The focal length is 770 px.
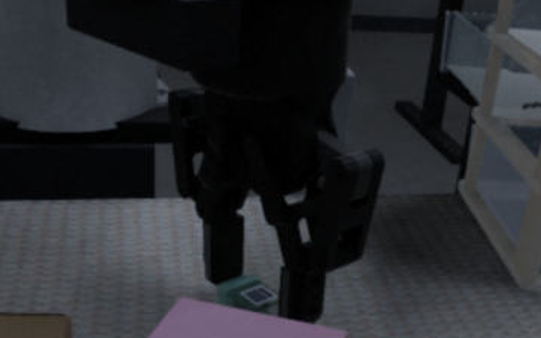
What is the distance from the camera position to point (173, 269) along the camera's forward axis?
47.0 cm

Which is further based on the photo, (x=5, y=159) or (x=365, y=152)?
(x=5, y=159)

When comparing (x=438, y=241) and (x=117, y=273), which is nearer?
(x=117, y=273)

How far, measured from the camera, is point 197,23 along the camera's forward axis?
28.1 cm

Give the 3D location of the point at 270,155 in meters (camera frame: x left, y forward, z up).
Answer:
(0.000, 0.357, 0.006)

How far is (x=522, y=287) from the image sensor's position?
1.562 ft

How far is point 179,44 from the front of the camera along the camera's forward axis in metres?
0.283

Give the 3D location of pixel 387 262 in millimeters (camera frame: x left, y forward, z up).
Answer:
(-76, 495, -61)

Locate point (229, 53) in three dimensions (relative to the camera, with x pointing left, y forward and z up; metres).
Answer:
(0.015, 0.294, 0.043)

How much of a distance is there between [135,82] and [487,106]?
0.961 feet

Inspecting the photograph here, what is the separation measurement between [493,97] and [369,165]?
270 mm

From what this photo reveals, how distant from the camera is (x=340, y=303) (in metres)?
0.446

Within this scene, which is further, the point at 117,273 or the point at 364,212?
the point at 117,273

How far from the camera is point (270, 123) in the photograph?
1.176ft

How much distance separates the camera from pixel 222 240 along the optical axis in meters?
0.422

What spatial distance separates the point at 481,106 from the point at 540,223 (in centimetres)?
14.0

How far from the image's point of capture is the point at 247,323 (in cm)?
30.1

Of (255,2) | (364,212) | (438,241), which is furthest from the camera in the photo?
(438,241)

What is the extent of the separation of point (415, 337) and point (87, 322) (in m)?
0.179

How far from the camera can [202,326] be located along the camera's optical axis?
0.297 m

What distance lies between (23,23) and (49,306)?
278 mm

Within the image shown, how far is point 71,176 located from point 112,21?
1.169 ft

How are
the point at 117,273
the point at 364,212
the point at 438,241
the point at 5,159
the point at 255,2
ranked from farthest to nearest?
the point at 5,159 → the point at 438,241 → the point at 117,273 → the point at 364,212 → the point at 255,2
